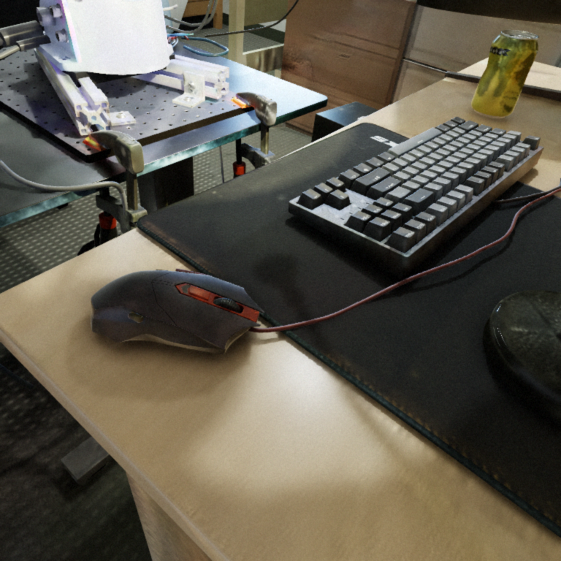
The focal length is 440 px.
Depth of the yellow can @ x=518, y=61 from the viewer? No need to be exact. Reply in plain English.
The yellow can @ x=518, y=61 appears at a camera distance of 66 centimetres.
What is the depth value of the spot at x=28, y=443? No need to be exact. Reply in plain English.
The range from the camera to the spot at x=28, y=443 is 103 centimetres.
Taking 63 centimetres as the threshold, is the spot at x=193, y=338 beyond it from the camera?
No.
